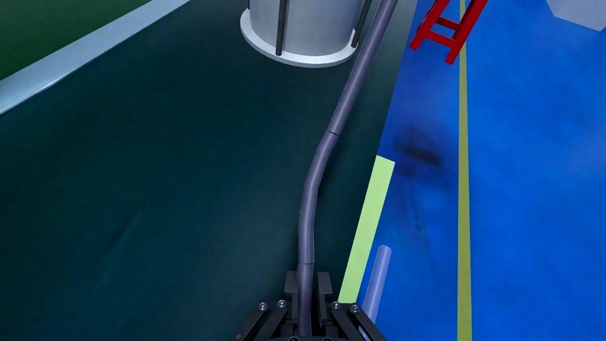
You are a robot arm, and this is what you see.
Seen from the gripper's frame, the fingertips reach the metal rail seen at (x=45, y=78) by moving 25.0 cm to the left, 13.3 cm up and 12.1 cm forward.
